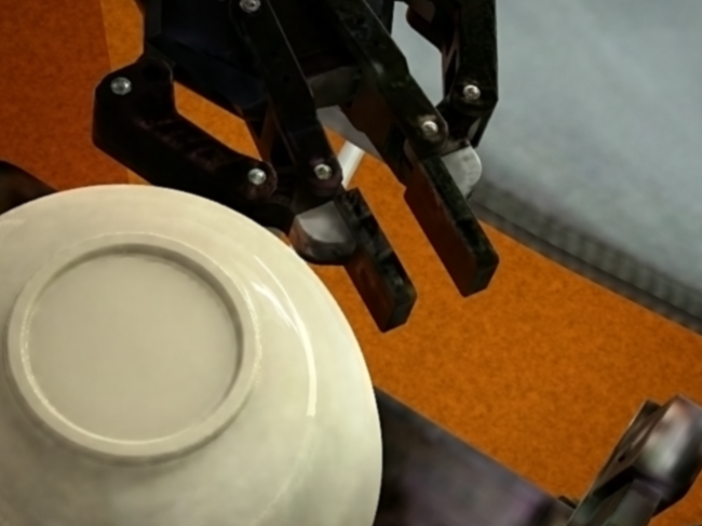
If I'm looking through this camera, how far away is the surface at (124, 38)? Use cm. Answer: 147.4 cm.
If I'm looking through this camera, how far away is the surface at (673, 427)? Use cm. Answer: 45.0 cm.
If I'm looking through this camera, how far away is the surface at (191, 296)? Use cm. Answer: 43.1 cm.
